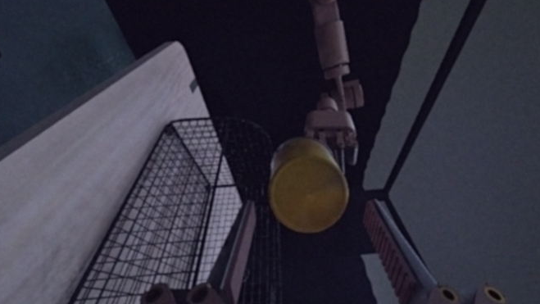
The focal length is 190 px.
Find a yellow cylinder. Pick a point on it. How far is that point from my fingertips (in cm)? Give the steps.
Where the fingertips would meet: at (308, 199), depth ≈ 15.6 cm
Yellow cylinder: at (306, 207), depth ≈ 14.6 cm
Ahead = object depth − fingertip depth = 14.6 − 15.6 = -1.0 cm
Right of the fingertips ≈ -0.2 cm
Down from the fingertips ≈ 0.4 cm
Total distance = √(ahead² + right² + down²) = √((-1.0)² + (-0.2)² + 0.4²) = 1.1 cm
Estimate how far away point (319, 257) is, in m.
1.608
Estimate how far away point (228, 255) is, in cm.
9.9
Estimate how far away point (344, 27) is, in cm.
111.6
